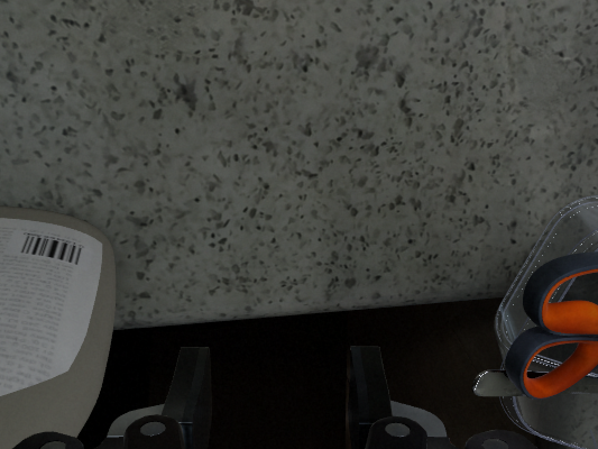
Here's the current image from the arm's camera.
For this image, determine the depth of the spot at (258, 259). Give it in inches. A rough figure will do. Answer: 16 inches
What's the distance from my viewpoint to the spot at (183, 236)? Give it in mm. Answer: 383 millimetres
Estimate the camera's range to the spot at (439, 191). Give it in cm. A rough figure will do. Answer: 39 centimetres
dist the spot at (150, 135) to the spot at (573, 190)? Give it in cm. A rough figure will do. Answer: 21 centimetres
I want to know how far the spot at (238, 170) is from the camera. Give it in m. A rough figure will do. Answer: 0.37 metres
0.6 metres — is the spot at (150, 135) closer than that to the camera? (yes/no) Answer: yes
